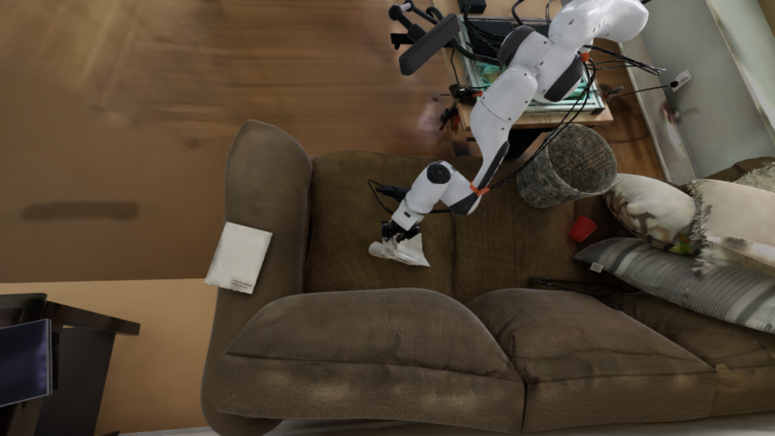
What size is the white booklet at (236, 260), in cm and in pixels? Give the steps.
Real size ≈ 18.1 cm
Edges: (227, 288), (249, 227)
Apparent size = √((249 - 227)² + (288 - 227)²) = 65 px
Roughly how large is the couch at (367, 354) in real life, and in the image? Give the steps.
Real size ≈ 64.9 cm
Edges: (228, 345), (511, 364)
Apparent size = √((511 - 228)² + (364 - 345)²) = 284 px
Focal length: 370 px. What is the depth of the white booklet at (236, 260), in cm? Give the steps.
Depth = focal length × real size / apparent size = 370 × 18.1 / 65 = 103.0 cm
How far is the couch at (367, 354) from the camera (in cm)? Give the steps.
Depth = focal length × real size / apparent size = 370 × 64.9 / 284 = 84.6 cm
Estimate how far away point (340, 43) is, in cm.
232.7
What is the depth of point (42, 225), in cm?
165.9
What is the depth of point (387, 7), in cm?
251.2
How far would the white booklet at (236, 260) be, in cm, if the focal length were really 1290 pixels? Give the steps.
Depth = focal length × real size / apparent size = 1290 × 18.1 / 65 = 359.2 cm
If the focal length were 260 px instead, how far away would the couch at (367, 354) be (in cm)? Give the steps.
Depth = focal length × real size / apparent size = 260 × 64.9 / 284 = 59.4 cm
